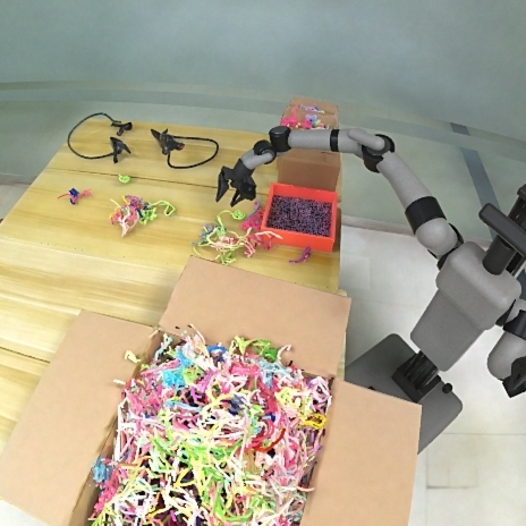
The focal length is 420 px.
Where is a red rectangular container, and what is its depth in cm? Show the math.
Position in the image: (315, 245)
Opposite edges: (264, 211), (335, 222)
Span in the image = sqrt((335 - 264)^2 + (222 - 211)^2) = 72 px
True span: about 23.3 cm
Distance from the camera = focal length * true span / span in the image = 420 * 23.3 / 72 = 135.9 cm
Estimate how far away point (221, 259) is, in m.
1.26
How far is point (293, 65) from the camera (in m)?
1.80
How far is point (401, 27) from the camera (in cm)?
157.7
